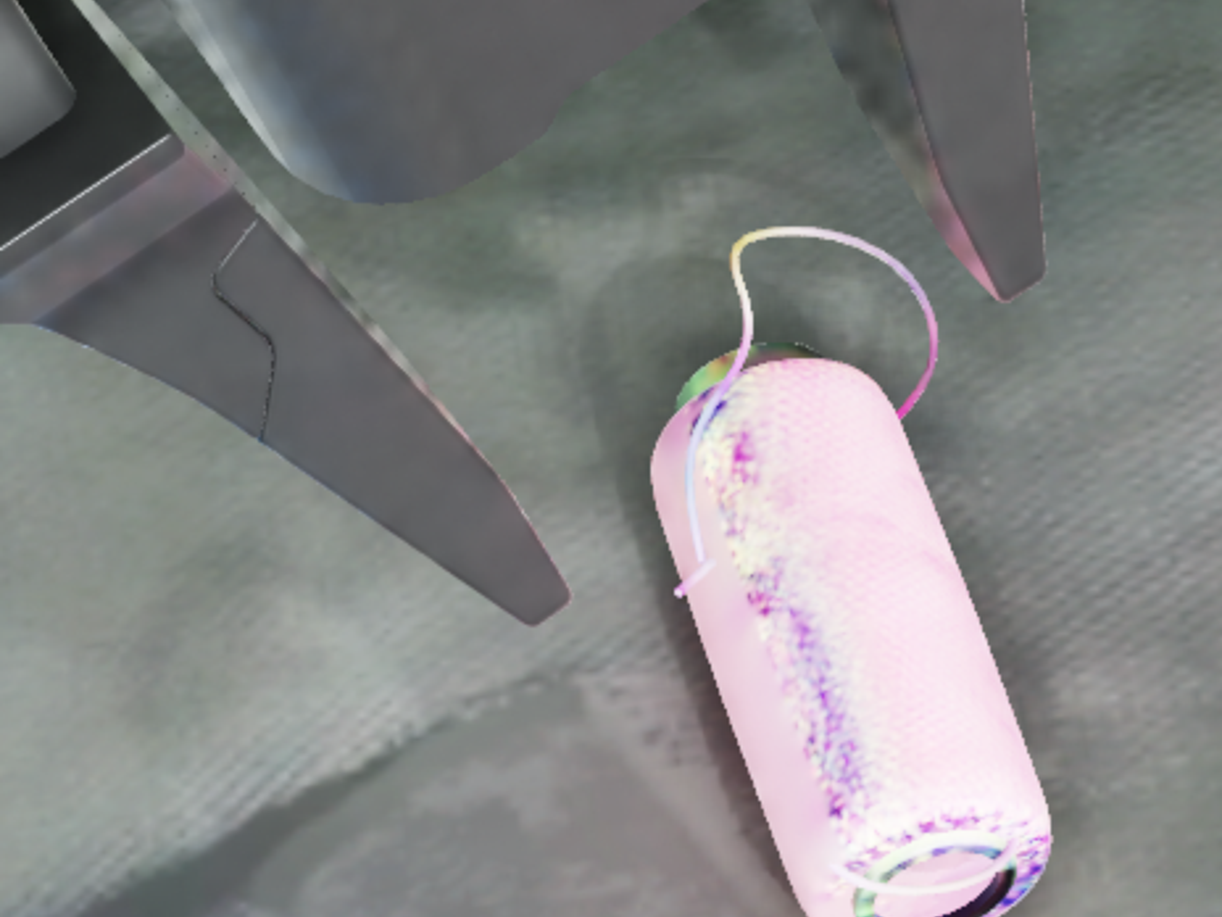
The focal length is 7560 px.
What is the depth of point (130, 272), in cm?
51.1
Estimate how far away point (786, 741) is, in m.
0.564
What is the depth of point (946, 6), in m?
0.535
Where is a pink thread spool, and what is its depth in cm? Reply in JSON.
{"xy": [867, 815], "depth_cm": 55.8}
